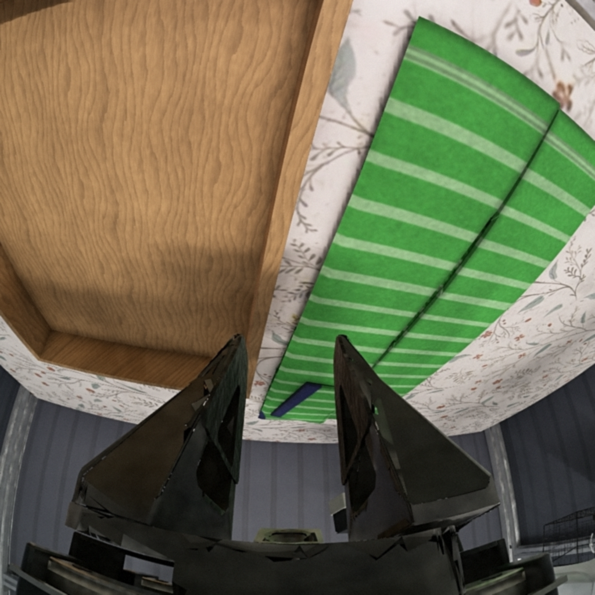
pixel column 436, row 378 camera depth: 34 cm.
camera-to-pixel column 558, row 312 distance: 24 cm.
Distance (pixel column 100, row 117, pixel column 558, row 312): 41 cm.
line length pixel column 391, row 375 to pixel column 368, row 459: 23 cm.
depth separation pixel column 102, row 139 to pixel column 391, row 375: 19 cm.
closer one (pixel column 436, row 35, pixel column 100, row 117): Pixel column 436, row 35.
